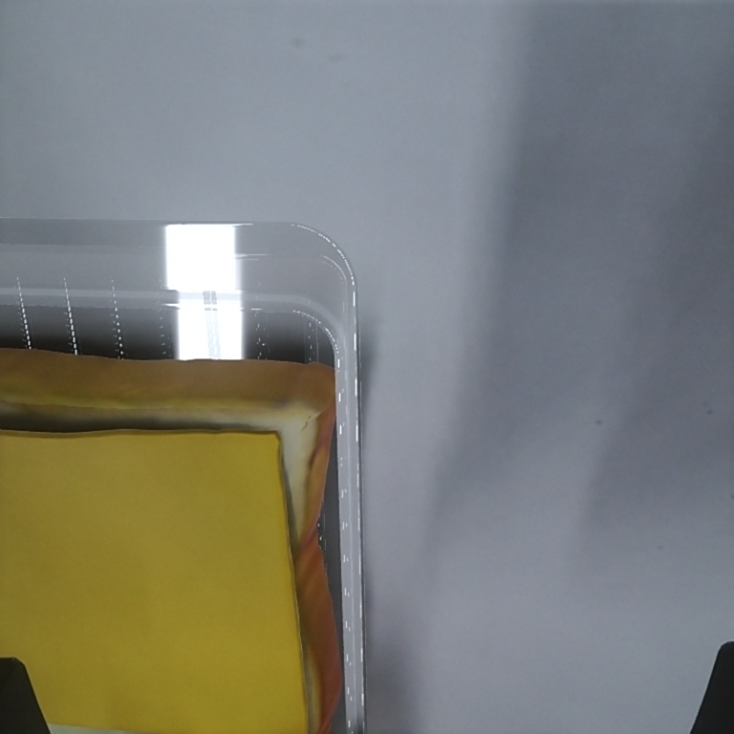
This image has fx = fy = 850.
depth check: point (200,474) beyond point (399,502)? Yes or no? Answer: No
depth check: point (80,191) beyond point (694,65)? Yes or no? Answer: Yes
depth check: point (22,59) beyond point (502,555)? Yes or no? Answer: No
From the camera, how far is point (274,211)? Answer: 0.179 m
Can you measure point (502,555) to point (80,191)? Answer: 0.127 m
